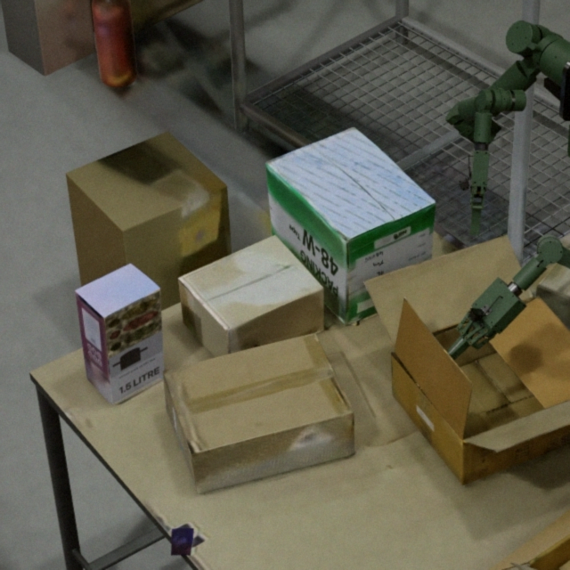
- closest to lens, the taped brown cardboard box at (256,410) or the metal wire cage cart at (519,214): The taped brown cardboard box
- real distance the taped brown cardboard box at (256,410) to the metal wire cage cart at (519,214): 1.8 m
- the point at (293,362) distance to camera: 4.6 m
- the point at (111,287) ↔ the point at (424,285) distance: 0.8 m
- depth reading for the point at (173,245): 5.9 m
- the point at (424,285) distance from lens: 4.7 m
